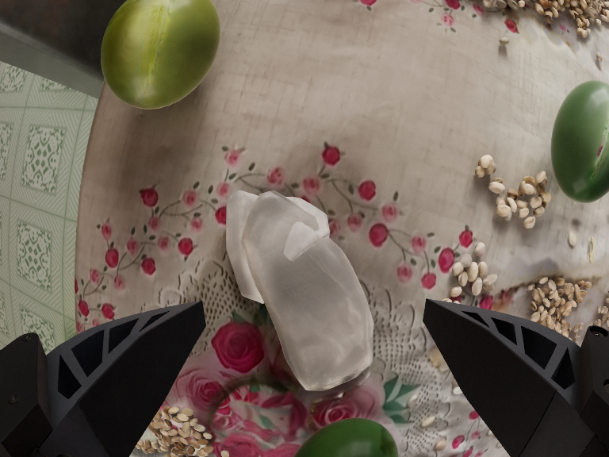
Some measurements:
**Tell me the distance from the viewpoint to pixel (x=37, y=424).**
0.031 m

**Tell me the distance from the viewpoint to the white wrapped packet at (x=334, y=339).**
0.149 m

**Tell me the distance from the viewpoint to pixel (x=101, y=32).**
0.175 m

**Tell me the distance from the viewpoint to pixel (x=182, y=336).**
0.095 m

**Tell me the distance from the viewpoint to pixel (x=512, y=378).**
0.058 m

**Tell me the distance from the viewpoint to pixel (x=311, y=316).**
0.145 m

